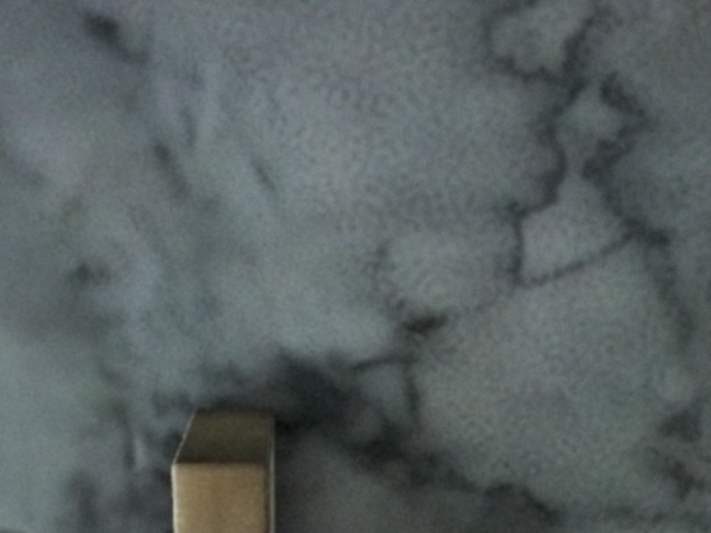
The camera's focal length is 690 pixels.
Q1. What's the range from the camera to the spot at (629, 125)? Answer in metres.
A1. 0.123 metres

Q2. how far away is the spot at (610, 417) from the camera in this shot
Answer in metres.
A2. 0.130 metres

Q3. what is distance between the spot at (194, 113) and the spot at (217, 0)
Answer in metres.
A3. 0.018 metres

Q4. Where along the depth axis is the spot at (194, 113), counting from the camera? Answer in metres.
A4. 0.116 metres

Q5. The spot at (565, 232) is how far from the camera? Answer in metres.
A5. 0.124 metres

